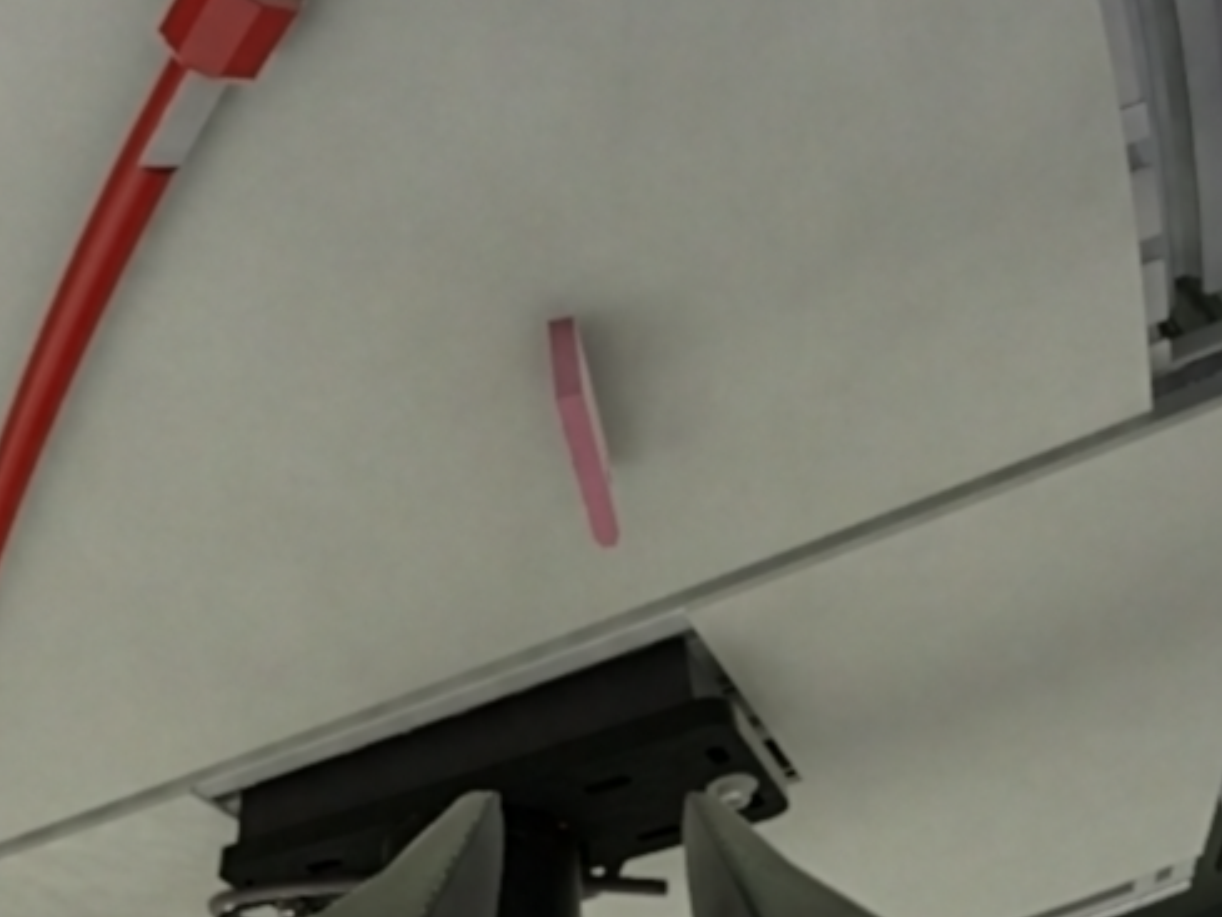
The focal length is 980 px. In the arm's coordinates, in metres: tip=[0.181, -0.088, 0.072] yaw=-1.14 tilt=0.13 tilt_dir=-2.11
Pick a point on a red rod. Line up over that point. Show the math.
Red rod: at (253, 1)
Going straight down, the gripper lands at: (542, 317)
Gap right in the picture ~ -0.043 m
Gap up in the picture ~ 0.085 m
Picture right, in the arm's axes = (cos(yaw), sin(yaw)) = (cos(-1.14), sin(-1.14)) = (0.418, -0.909)
Picture up, in the arm's axes = (-sin(yaw), cos(yaw)) = (0.909, 0.418)
Move = gap right * picture right + gap up * picture up = -0.043 * (0.418, -0.909) + 0.085 * (0.909, 0.418) = (0.059, 0.075) m
Goal = tip + move = (0.181, -0.088) + (0.059, 0.075) = (0.240, -0.013) m
Length of the move = sqrt(0.059**2 + 0.075**2) = 0.095 m
Lined up to begin with (within 0.02 m)? 0.095 >= 0.02, so no
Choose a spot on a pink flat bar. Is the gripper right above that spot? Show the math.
Pink flat bar: at (578, 423)
Going straight down, the gripper lands at: (542, 317)
Gap right in the picture ~ 0.006 m
Gap up in the picture ~ -0.007 m
Picture right, in the arm's axes = (cos(yaw), sin(yaw)) = (cos(-1.14), sin(-1.14)) = (0.418, -0.909)
Picture up, in the arm's axes = (-sin(yaw), cos(yaw)) = (0.909, 0.418)
Move = gap right * picture right + gap up * picture up = 0.006 * (0.418, -0.909) + (-0.007) * (0.909, 0.418) = (-0.004, -0.008) m
Goal = tip + move = (0.181, -0.088) + (-0.004, -0.008) = (0.177, -0.096) m
Length of the move = sqrt((-0.004)**2 + (-0.008)**2) = 0.009 m
Lined up (within 0.02 m)? 0.009 < 0.02, so yes
